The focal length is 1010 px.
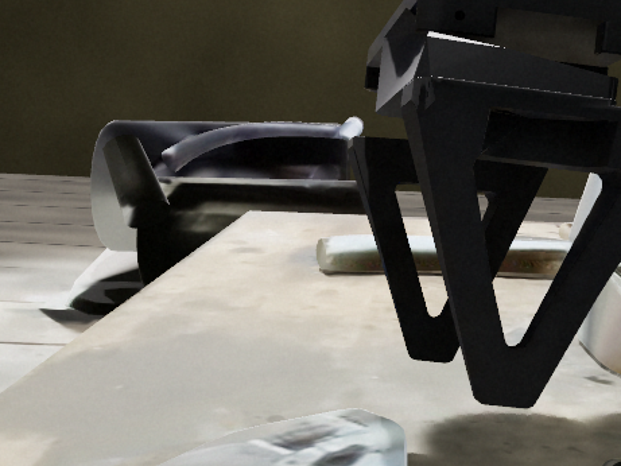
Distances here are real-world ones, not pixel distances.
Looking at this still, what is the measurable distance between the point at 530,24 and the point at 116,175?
109.6 centimetres

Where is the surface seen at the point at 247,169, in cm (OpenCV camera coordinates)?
(-9.0, -9.1, 143.2)

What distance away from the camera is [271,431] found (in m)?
0.33

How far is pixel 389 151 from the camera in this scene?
0.34 metres

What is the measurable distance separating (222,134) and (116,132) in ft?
0.76

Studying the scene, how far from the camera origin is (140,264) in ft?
4.40

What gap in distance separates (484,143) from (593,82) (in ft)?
0.09

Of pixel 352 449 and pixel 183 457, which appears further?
pixel 183 457

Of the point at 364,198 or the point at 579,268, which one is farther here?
the point at 364,198

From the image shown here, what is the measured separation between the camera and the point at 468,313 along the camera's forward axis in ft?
0.79

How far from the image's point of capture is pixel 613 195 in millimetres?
237

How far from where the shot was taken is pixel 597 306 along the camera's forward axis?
47.2cm

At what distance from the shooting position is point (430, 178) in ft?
0.76

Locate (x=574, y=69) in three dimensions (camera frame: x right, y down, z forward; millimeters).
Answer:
(59, -37, 227)

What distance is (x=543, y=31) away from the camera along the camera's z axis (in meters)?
0.26

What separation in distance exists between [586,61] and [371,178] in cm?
8.2

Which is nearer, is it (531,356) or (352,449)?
(531,356)

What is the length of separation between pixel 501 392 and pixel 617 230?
0.156ft

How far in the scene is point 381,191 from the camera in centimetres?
33.9

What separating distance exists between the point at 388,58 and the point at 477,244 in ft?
0.23

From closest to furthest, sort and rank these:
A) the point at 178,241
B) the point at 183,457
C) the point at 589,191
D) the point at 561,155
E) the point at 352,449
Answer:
the point at 561,155, the point at 352,449, the point at 183,457, the point at 589,191, the point at 178,241

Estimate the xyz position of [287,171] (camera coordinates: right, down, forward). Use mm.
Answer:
(-32, -87, 1428)

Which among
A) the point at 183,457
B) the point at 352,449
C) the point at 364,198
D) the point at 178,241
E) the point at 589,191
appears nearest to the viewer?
the point at 352,449
